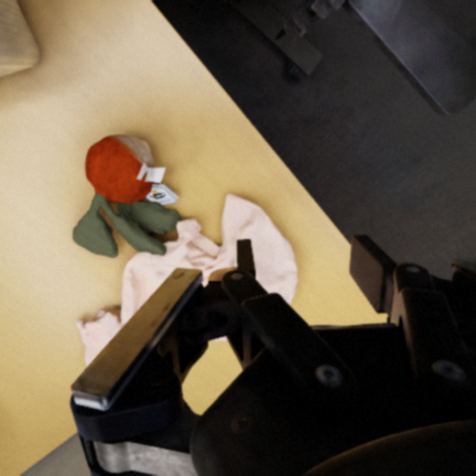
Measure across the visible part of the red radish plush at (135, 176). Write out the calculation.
Real size ≈ 13.2 cm
Edges: (124, 240), (142, 137)
Apparent size = √((142 - 124)² + (240 - 137)²) = 105 px
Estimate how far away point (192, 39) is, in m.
1.015
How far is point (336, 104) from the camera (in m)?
1.123
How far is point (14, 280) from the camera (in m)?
0.487
